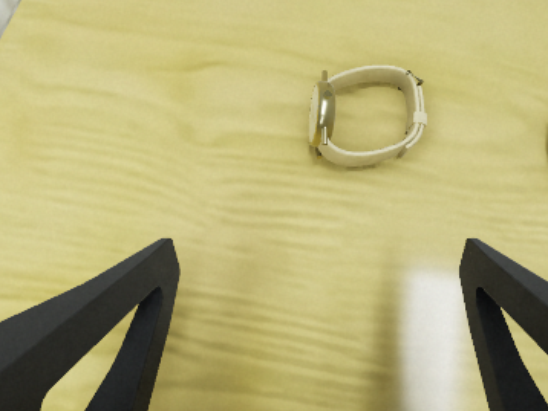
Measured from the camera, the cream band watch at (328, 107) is 192 mm away.
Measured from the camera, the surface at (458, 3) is 241 mm away.
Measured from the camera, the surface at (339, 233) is 202 mm away.
